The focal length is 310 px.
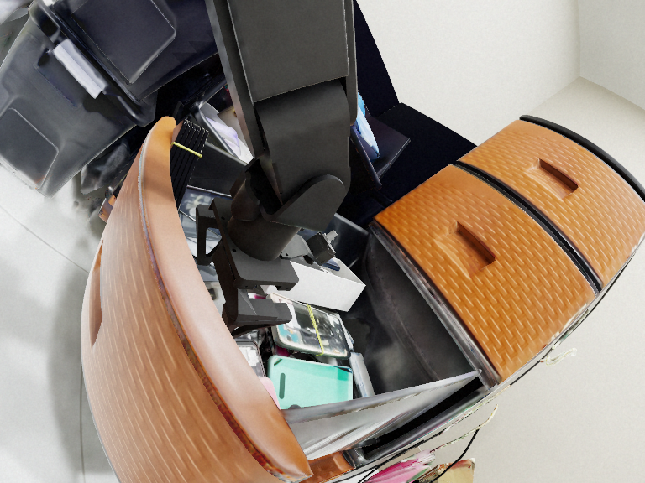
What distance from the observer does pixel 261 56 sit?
0.449 feet

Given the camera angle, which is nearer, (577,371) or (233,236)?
(233,236)

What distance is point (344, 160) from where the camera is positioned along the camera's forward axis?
219 millimetres

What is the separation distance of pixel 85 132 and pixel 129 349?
0.42 metres

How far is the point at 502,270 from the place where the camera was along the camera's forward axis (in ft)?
1.39

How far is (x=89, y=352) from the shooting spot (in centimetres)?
21.5

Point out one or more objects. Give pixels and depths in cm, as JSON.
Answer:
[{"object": "black storage bin", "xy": [97, 70], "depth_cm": 30.3}, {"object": "drawer", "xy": [495, 246], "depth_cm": 44.9}]

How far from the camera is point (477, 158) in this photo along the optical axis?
0.59 metres

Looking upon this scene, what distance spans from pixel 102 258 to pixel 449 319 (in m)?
0.46

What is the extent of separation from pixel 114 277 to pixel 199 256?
15.3 centimetres

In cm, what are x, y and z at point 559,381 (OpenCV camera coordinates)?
(95.1, 56.4, 88.3)

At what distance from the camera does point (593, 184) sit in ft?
1.34

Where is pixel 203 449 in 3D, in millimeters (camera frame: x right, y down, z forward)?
(-55, 96, 111)

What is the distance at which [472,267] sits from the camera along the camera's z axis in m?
0.45

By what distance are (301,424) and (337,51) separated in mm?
212

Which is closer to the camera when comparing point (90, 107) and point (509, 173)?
point (90, 107)

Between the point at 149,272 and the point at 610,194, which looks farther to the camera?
the point at 610,194

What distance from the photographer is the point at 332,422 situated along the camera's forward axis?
0.591ft
